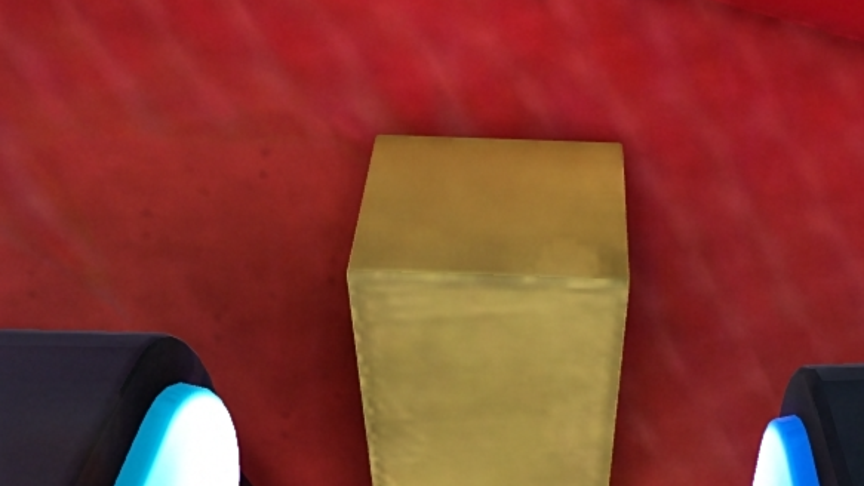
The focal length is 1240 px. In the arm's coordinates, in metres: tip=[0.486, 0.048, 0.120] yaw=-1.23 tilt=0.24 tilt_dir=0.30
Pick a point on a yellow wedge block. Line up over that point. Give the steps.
Yellow wedge block: at (503, 380)
Going straight down, the gripper lands at: (507, 295)
Offset right in the picture ≈ 0.000 m
Offset up in the picture ≈ -0.013 m
Picture right, in the arm's axes = (cos(yaw), sin(yaw)) = (cos(-1.23), sin(-1.23)) = (0.334, -0.942)
Picture up, in the arm's axes = (-sin(yaw), cos(yaw)) = (0.942, 0.334)
Move = offset right × picture right + offset up × picture up = 0.000 × (0.334, -0.942) + (-0.013) × (0.942, 0.334) = (-0.012, -0.004) m
Goal = tip + move = (0.486, 0.048) + (-0.012, -0.004) = (0.474, 0.044) m
Length of the move = √((-0.012)² + (-0.004)²) = 0.013 m
Lined up before the move (within 0.02 m)? 0.013 < 0.02, so yes
